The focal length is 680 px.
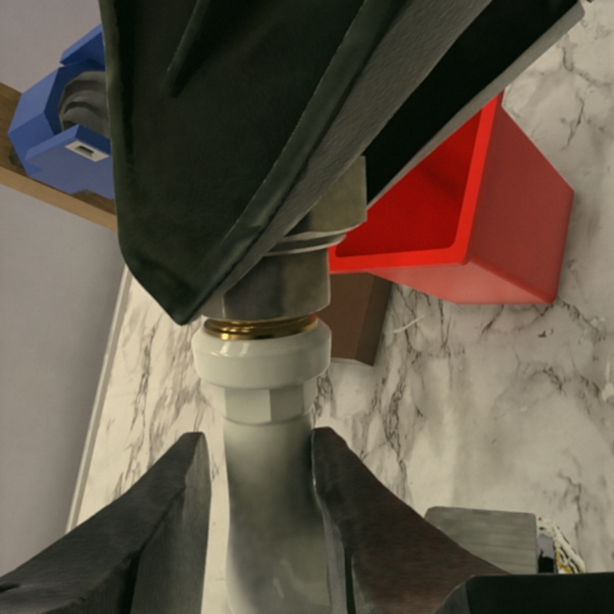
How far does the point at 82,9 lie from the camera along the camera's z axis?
79.1 centimetres

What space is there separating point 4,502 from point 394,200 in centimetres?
49.1

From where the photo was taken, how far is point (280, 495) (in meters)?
0.134

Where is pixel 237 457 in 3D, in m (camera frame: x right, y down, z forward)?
(-0.014, 0.030, 0.134)

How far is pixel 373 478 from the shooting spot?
108 mm

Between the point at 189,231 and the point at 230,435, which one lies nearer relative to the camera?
the point at 189,231

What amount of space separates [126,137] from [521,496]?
0.947 feet

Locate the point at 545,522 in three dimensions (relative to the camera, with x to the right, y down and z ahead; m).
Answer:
(0.046, 0.041, 0.130)

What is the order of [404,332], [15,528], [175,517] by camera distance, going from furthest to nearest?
[15,528] → [404,332] → [175,517]

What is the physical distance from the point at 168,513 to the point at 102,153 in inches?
9.36

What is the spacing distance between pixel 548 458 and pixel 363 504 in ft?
0.843

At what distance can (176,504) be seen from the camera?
0.330ft

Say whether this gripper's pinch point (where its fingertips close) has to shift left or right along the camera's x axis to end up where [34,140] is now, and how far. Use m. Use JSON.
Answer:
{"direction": "left", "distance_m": 0.130}

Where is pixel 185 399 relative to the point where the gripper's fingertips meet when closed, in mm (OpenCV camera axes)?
(-98, 56, 449)

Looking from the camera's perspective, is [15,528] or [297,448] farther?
[15,528]

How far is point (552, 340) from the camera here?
13.59 inches

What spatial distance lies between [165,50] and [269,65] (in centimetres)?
1.6

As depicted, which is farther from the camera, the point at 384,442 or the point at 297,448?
the point at 384,442

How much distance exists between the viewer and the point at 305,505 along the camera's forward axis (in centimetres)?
13.8

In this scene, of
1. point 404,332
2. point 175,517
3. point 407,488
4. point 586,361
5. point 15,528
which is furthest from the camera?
point 15,528

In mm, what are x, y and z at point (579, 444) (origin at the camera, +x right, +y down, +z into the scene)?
(127, 64, 318)

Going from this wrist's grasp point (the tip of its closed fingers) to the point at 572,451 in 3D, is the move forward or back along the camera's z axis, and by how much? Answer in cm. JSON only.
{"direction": "forward", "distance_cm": 17.9}

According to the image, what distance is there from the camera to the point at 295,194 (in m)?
0.093

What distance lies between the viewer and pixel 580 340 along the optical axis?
0.334m

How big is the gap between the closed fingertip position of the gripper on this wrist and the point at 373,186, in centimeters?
5.3

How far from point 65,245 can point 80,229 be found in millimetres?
27

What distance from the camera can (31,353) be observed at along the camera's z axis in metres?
0.682
